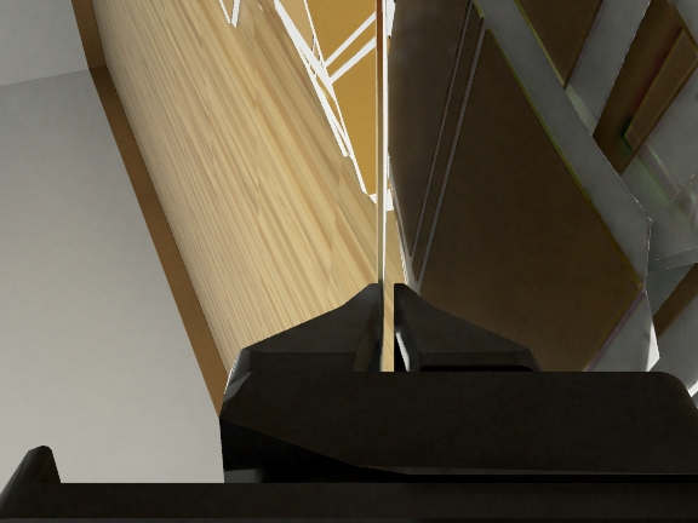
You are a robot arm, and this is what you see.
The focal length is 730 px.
Report the depth value at the spot at (205, 62). -> 1.373 m
What's the straight distance from the spot at (473, 212) over to the spot at (551, 230)? -> 0.064 m
Is it the case that the spot at (410, 26) is closer to the camera than the spot at (368, 394)? -> no
Which is farther out, the spot at (551, 230) or the spot at (573, 469)? -> the spot at (551, 230)
